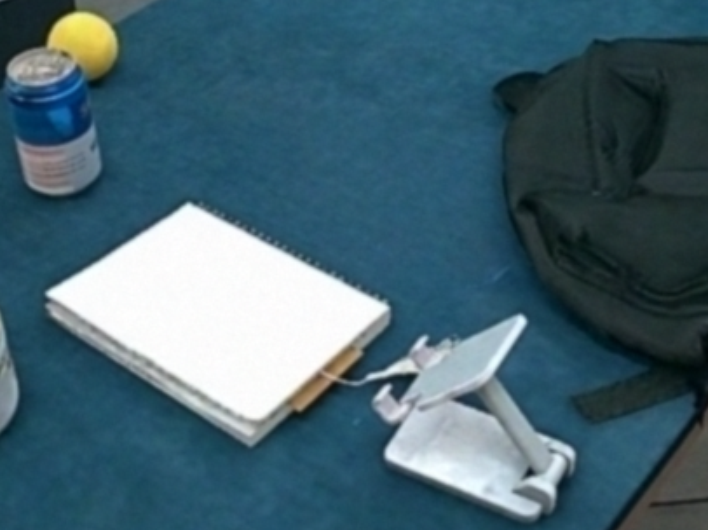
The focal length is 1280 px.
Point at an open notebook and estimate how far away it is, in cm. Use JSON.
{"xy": [217, 358], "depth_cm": 89.5}
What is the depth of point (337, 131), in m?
1.145
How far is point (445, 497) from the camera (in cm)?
81.8
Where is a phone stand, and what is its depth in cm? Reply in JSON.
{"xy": [504, 440], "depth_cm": 84.3}
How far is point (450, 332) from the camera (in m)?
0.938
